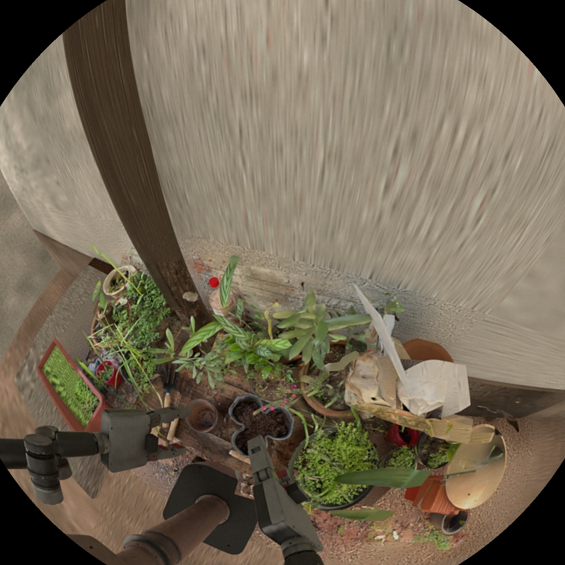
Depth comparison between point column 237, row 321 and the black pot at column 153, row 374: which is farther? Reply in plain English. Of point column 237, row 321 and the black pot at column 153, row 374, the more remote from the camera is point column 237, row 321.
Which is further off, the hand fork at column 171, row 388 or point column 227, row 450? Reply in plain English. Looking at the hand fork at column 171, row 388 and point column 227, row 450, the one further back is the hand fork at column 171, row 388.
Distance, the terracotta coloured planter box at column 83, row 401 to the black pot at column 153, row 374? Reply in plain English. Taking depth into account, the terracotta coloured planter box at column 83, row 401 and the black pot at column 153, row 374 are 34.9 centimetres apart.
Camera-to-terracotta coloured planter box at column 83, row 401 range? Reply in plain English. The terracotta coloured planter box at column 83, row 401 sits 54.1 centimetres from the camera.
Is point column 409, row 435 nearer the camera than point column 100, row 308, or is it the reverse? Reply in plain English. Of point column 100, row 308 and point column 409, row 435, the one nearer the lens is point column 409, row 435.
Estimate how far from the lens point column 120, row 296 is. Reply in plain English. The estimated depth of point column 120, row 296 from the camera is 90.6 centimetres.
